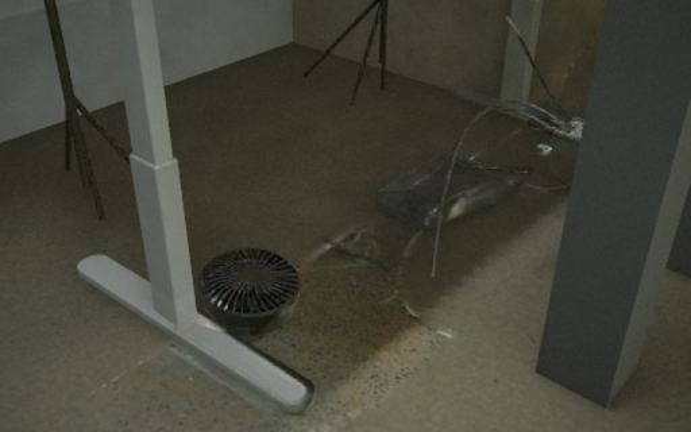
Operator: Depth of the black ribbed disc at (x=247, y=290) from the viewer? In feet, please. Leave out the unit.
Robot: 4.8
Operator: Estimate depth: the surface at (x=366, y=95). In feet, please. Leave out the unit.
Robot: 8.3
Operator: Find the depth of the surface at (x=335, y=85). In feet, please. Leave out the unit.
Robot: 8.6
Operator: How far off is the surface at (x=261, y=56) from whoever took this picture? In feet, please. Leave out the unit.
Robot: 9.4
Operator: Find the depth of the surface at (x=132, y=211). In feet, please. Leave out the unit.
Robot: 6.1
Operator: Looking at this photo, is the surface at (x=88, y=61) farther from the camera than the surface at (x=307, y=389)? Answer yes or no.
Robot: Yes
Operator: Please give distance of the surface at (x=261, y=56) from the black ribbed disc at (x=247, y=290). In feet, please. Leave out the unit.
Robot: 5.3
